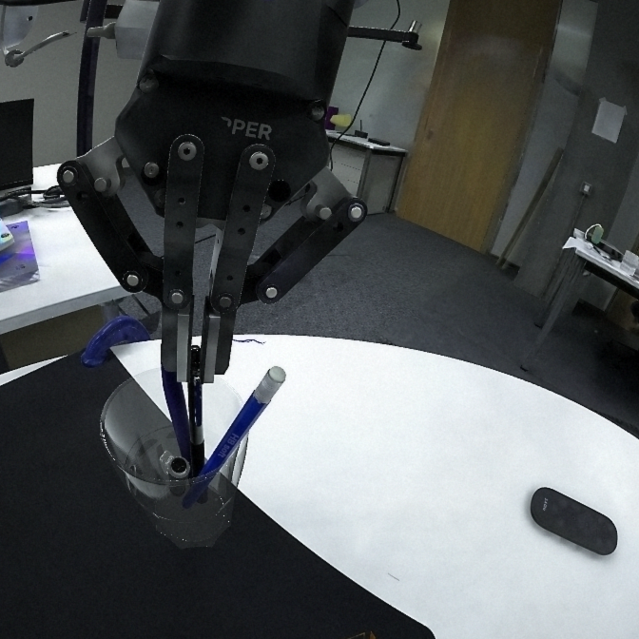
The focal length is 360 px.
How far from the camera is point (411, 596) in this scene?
0.682ft

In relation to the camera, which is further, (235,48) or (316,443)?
(316,443)

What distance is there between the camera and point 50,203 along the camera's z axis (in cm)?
58.9

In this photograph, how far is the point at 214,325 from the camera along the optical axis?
0.149 metres

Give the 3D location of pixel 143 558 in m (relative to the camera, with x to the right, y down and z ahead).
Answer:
(-0.123, 0.168, 0.195)

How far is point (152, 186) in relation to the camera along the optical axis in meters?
0.117

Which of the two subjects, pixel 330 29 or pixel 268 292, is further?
pixel 268 292

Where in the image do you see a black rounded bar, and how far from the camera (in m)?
[570,517], 0.261 m

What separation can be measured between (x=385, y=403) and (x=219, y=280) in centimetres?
28.4

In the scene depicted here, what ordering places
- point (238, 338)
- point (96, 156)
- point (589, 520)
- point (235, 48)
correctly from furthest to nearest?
point (238, 338) > point (589, 520) > point (96, 156) > point (235, 48)

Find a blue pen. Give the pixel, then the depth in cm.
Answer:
(238, 429), 14.9 cm

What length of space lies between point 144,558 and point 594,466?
477 mm

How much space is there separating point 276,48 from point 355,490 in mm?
303

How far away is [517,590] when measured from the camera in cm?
21.0

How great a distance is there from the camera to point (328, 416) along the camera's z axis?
35.0 centimetres

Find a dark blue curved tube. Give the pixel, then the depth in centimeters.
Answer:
[91, 358], 32.9 centimeters

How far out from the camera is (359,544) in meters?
0.242

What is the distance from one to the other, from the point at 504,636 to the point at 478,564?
0.070 metres

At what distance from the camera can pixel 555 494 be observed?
285 mm

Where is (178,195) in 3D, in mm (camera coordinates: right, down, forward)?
(-49, -43, 115)
